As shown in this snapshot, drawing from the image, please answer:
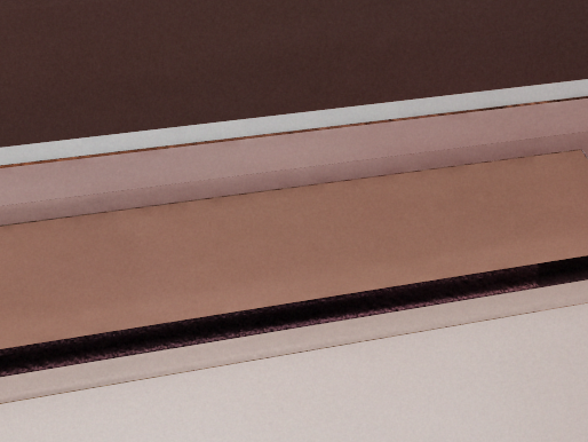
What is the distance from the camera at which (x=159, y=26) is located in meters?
0.464

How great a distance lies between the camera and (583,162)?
54.6 centimetres

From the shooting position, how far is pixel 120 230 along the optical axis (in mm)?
482

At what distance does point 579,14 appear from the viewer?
53.0 cm

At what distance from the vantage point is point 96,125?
0.495 metres

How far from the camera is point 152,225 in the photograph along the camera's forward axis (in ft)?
1.597

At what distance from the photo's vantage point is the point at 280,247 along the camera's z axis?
482mm

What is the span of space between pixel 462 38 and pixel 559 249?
124 mm

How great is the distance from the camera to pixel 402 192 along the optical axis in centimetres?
51.7

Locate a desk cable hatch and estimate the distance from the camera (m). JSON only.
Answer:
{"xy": [316, 258], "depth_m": 0.478}

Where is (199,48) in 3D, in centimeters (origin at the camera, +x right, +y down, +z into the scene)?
(-4.7, -8.5, 47.9)

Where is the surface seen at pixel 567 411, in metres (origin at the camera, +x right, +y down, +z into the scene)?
(0.122, 0.085, 0.423)
